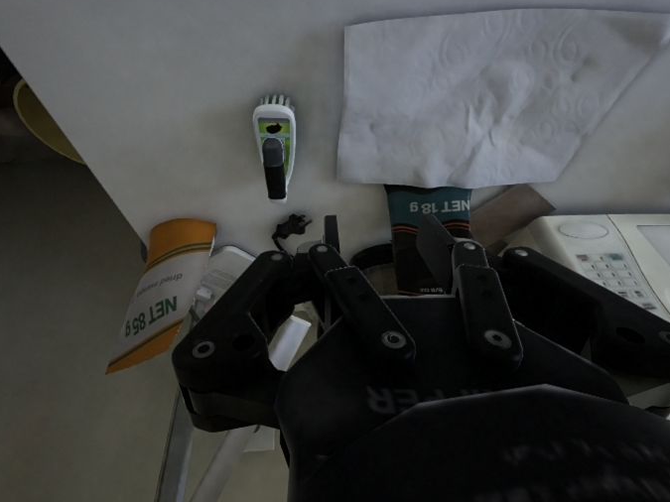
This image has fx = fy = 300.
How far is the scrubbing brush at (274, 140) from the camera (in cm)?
28.9
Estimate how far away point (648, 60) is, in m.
0.269
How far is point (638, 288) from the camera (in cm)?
35.8
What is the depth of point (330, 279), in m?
0.100
